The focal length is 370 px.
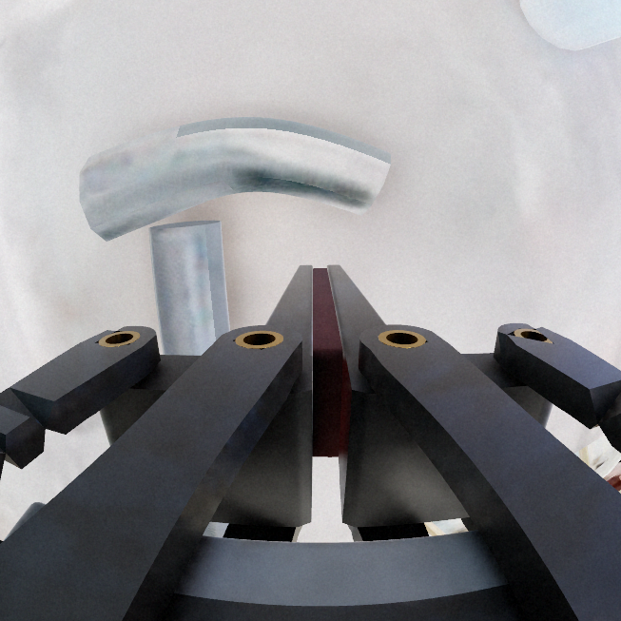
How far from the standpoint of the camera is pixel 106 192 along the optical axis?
124 mm

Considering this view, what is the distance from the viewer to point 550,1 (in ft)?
0.349

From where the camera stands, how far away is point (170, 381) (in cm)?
4.4

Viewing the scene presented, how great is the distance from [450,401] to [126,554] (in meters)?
0.027

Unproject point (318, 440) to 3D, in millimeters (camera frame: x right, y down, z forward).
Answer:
(1, 22, 61)

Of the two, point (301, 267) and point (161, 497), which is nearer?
point (161, 497)

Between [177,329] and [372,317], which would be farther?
[177,329]

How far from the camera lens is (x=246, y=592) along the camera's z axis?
1.7 centimetres

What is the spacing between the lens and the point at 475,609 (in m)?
0.015

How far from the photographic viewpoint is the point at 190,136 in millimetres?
127

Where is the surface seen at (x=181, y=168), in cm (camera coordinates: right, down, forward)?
(-4.8, -5.4, 12.7)

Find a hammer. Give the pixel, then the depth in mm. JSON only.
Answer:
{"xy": [128, 184], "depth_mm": 125}

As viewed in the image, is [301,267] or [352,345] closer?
[352,345]

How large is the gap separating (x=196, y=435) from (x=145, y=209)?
131 millimetres

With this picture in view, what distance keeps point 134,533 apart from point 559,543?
0.079ft

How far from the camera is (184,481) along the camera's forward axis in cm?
2.1

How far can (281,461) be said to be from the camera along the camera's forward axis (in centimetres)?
4.4

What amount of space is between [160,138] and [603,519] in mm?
161
